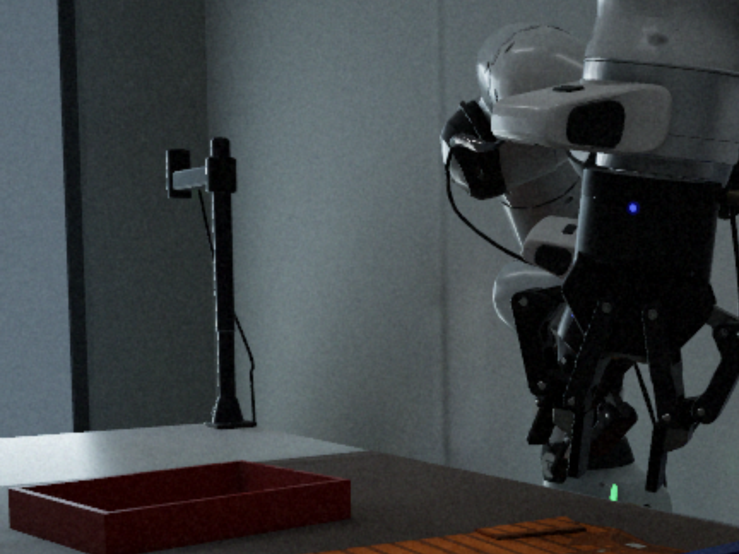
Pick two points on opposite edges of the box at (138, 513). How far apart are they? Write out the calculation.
Physical size: about 34.5 cm
Edges: (12, 528), (350, 488)
Apparent size = sqrt((350 - 12)^2 + (528 - 488)^2) = 340 px
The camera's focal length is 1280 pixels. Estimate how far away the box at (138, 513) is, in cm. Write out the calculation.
Depth = focal length * physical size / apparent size = 1280 * 34.5 / 340 = 129.9 cm
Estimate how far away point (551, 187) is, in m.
1.55
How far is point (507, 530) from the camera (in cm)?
127.0
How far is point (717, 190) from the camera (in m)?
0.68
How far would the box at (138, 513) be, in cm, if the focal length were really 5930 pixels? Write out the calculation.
Depth = focal length * physical size / apparent size = 5930 * 34.5 / 340 = 601.7 cm
